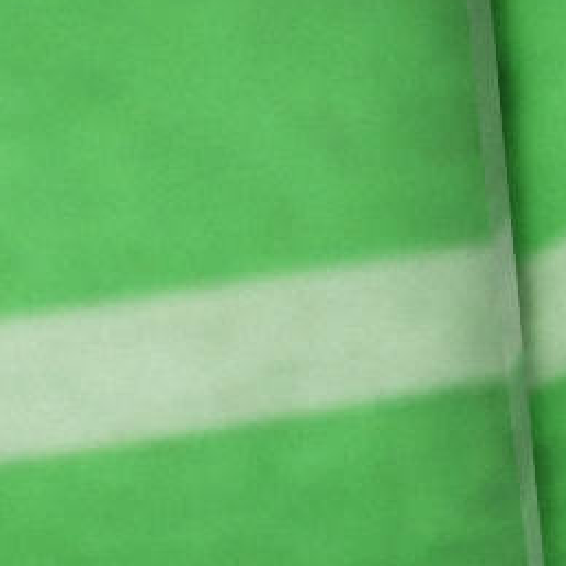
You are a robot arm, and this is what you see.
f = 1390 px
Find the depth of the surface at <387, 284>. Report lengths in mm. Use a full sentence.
The scene depth at the surface at <387, 284> is 62 millimetres.
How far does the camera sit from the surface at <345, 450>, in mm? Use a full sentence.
The surface at <345, 450> lies at roughly 67 millimetres from the camera.
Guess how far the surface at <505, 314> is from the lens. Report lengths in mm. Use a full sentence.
The picture puts the surface at <505, 314> at a depth of 64 millimetres.
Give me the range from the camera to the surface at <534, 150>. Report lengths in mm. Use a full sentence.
Relative to the camera, the surface at <534, 150> sits at a depth of 65 millimetres.
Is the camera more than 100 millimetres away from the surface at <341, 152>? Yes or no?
No
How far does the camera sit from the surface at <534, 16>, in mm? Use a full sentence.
Relative to the camera, the surface at <534, 16> sits at a depth of 62 millimetres.
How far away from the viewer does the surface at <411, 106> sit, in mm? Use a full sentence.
The range from the camera to the surface at <411, 106> is 58 millimetres.
